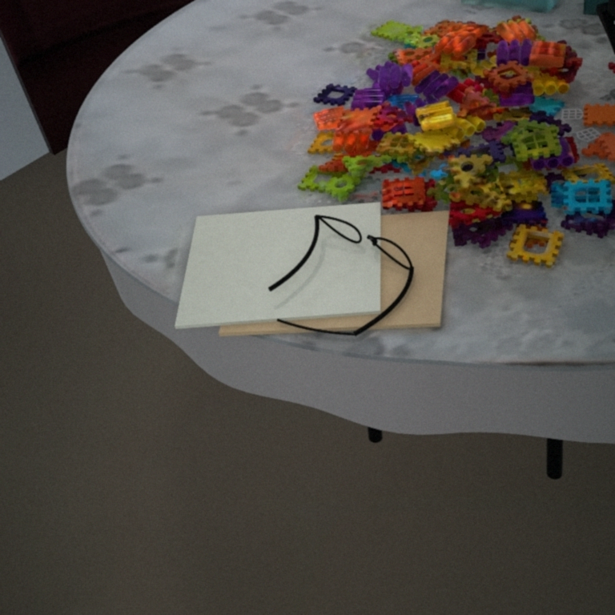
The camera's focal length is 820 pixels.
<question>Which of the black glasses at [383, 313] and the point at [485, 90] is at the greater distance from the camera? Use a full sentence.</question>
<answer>Depth comparison of the black glasses at [383, 313] and the point at [485, 90]: the farther is the point at [485, 90].</answer>
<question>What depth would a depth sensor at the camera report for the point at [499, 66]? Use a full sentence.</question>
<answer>The distance between the lens and the point at [499, 66] is 103.0 cm.</answer>
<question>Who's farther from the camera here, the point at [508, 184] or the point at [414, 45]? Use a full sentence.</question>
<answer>For the point at [508, 184] versus the point at [414, 45], the deeper object is the point at [414, 45].</answer>
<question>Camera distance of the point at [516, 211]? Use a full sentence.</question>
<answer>The camera is separated from the point at [516, 211] by 88.4 cm.</answer>
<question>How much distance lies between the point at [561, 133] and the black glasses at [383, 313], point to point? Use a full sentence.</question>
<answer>The 3D distance between the point at [561, 133] and the black glasses at [383, 313] comes to 33.6 cm.</answer>
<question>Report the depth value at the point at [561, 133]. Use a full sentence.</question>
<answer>The point at [561, 133] appears at a camera distance of 94.9 cm.</answer>
